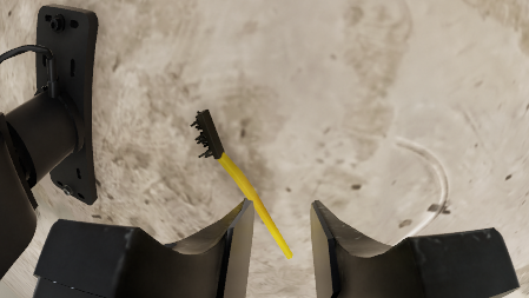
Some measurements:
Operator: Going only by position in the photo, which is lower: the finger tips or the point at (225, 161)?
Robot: the finger tips
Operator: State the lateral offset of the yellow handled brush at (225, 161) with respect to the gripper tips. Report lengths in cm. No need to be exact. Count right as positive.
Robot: -4
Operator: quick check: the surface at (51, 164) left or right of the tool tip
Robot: left
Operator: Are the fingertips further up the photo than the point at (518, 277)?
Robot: yep
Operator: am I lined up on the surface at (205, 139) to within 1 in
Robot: nope
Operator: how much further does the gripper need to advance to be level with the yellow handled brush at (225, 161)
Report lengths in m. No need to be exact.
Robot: 0.04
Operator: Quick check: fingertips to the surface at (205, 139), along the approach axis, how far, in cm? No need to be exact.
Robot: 5
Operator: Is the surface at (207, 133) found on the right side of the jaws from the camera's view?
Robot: nope
